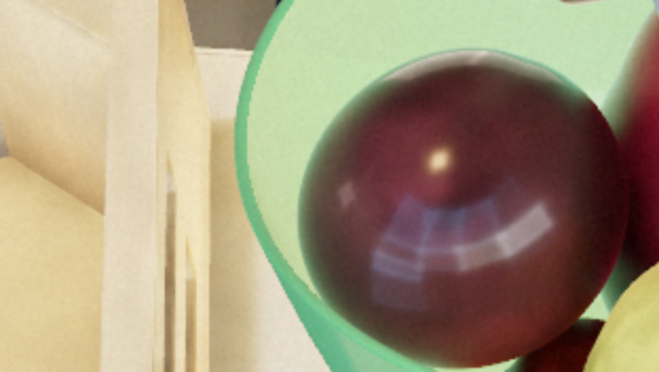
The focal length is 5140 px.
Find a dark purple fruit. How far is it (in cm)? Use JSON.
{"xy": [453, 212], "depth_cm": 80.9}
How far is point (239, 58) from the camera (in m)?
0.968
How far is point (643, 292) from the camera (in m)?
0.798
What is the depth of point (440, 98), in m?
0.820
